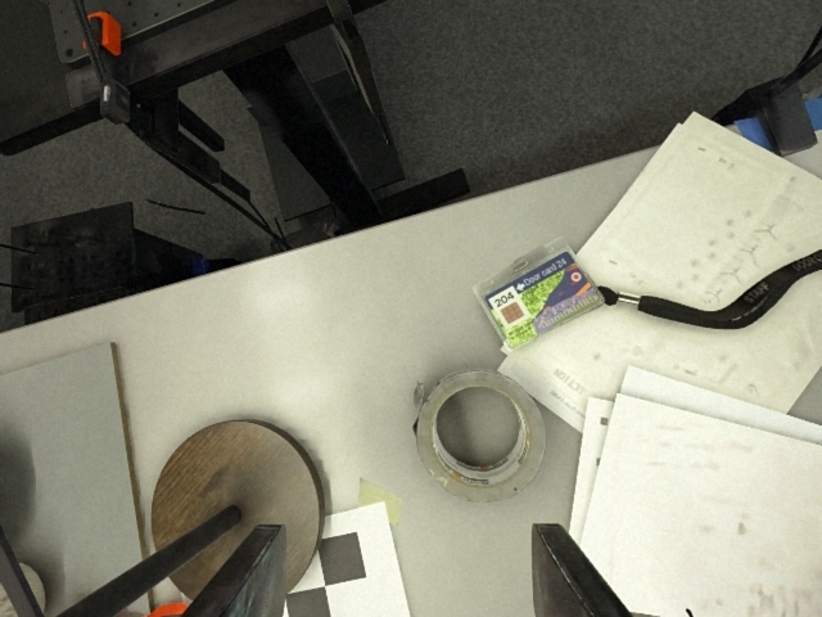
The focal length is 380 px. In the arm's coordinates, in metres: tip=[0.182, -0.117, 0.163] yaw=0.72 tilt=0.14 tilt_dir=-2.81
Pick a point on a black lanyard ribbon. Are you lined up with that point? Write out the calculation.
Black lanyard ribbon: pixel (674, 316)
Going straight down, the gripper lands at: (446, 407)
Gap right in the picture ≈ 0.197 m
Gap up in the picture ≈ 0.082 m
Picture right, in the arm's axes = (cos(yaw), sin(yaw)) = (cos(0.72), sin(0.72)) = (0.752, 0.659)
Picture up, in the arm's axes = (-sin(yaw), cos(yaw)) = (-0.659, 0.752)
Move = gap right × picture right + gap up × picture up = 0.197 × (0.752, 0.659) + 0.082 × (-0.659, 0.752) = (0.094, 0.191) m
Target = tip + move = (0.182, -0.117) + (0.094, 0.191) = (0.276, 0.074) m
Distance to move = √(0.094² + 0.191²) = 0.213 m
Lined up (within 0.02 m)? 0.213 ≥ 0.02, so no
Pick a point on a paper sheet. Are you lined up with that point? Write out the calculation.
Paper sheet: pixel (587, 469)
Going straight down, the gripper lands at: (446, 407)
Gap right in the picture ≈ 0.122 m
Gap up in the picture ≈ -0.049 m
Picture right, in the arm's axes = (cos(yaw), sin(yaw)) = (cos(0.72), sin(0.72)) = (0.752, 0.659)
Picture up, in the arm's axes = (-sin(yaw), cos(yaw)) = (-0.659, 0.752)
Move = gap right × picture right + gap up × picture up = 0.122 × (0.752, 0.659) + (-0.049) × (-0.659, 0.752) = (0.124, 0.044) m
Target = tip + move = (0.182, -0.117) + (0.124, 0.044) = (0.306, -0.073) m
Distance to move = √(0.124² + 0.044²) = 0.132 m
Lined up (within 0.02 m)? 0.132 ≥ 0.02, so no
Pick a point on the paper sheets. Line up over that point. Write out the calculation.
Paper sheets: pixel (771, 207)
Going straight down, the gripper lands at: (446, 407)
Gap right in the picture ≈ 0.287 m
Gap up in the picture ≈ 0.179 m
Picture right, in the arm's axes = (cos(yaw), sin(yaw)) = (cos(0.72), sin(0.72)) = (0.752, 0.659)
Picture up, in the arm's axes = (-sin(yaw), cos(yaw)) = (-0.659, 0.752)
Move = gap right × picture right + gap up × picture up = 0.287 × (0.752, 0.659) + 0.179 × (-0.659, 0.752) = (0.098, 0.324) m
Target = tip + move = (0.182, -0.117) + (0.098, 0.324) = (0.280, 0.207) m
Distance to move = √(0.098² + 0.324²) = 0.338 m
Lined up before moving (within 0.02 m)? 0.338 ≥ 0.02, so no
